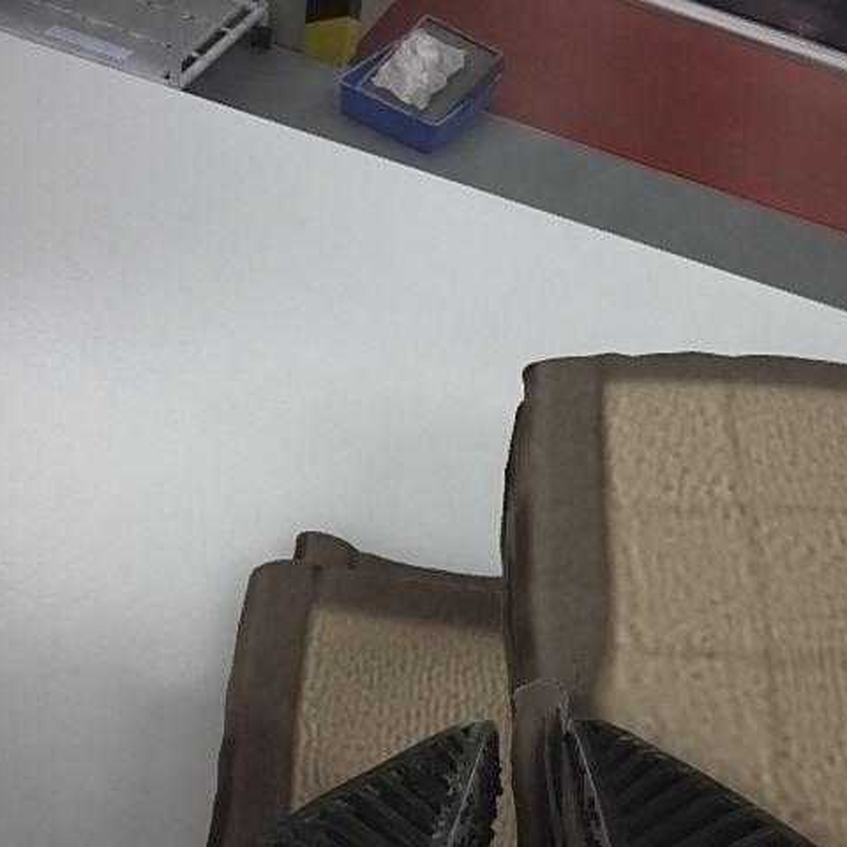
Operator: What's the minimum gripper opening that fits around the container located at column 443, row 83? Answer in a sentence.
Robot: The container located at column 443, row 83 measures 24cm across.
Operator: How far from the camera would you say the container located at column 443, row 83 is? Answer in a sentence.
Robot: Measured from the camera, the container located at column 443, row 83 is 192cm away.
